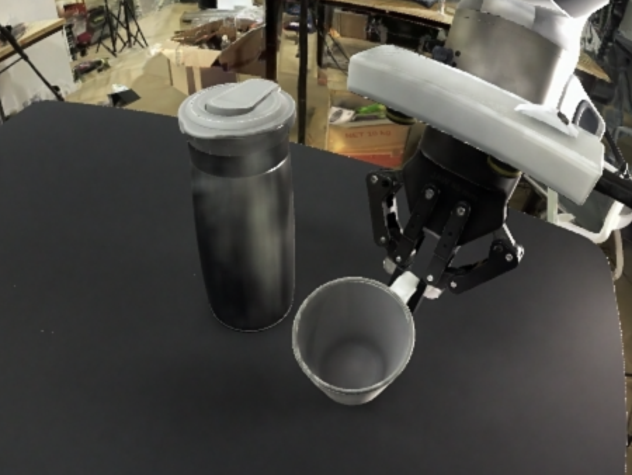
Input: At what distance from the camera does the grey lid at pixel column 236, row 104 appear (inches)?
Output: ~10.6 in
Input: Find the distance between the white mug at pixel column 377, row 335 and the camera. In inches, please.
Output: ~13.9 in
Input: The metal flask at pixel column 259, row 295 is how far from the camera (inches)?
Output: ~14.6 in
Input: How far does pixel column 569, row 241 lie from the point of view of this shot (inches)?
Output: ~22.1 in
Input: Compute the depth of pixel column 267, row 343 in camera coordinates. In inches, please.
Output: ~15.9 in
Input: Give me the depth of pixel column 530, row 248. In inches, please.
Output: ~21.3 in
